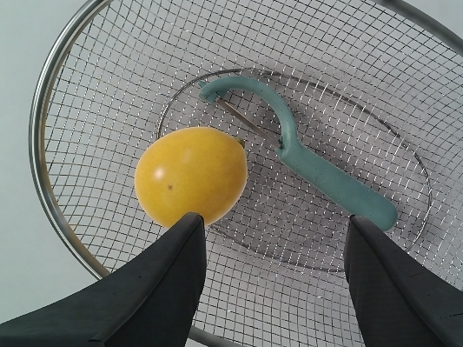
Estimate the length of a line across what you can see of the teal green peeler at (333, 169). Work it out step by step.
True size ≈ 15.3 cm
Edges: (218, 79), (396, 219)
Apparent size = √((396 - 218)² + (219 - 79)²) = 226 px
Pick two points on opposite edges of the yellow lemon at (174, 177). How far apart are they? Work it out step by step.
True size ≈ 6.1 cm
Edges: (134, 180), (247, 174)
Apparent size = √((247 - 134)² + (180 - 174)²) = 113 px
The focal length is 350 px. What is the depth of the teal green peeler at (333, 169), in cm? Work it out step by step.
Distance = focal length × true size / apparent size = 350 × 15.3 / 226 = 23.7 cm
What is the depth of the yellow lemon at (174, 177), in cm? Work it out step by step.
Distance = focal length × true size / apparent size = 350 × 6.1 / 113 = 18.9 cm
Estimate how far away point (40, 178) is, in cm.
17.1
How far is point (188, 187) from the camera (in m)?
0.180
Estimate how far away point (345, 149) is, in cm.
26.6
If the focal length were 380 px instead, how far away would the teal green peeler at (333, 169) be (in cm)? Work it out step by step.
Distance = focal length × true size / apparent size = 380 × 15.3 / 226 = 25.7 cm
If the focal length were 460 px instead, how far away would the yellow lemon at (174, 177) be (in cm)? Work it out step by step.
Distance = focal length × true size / apparent size = 460 × 6.1 / 113 = 24.8 cm
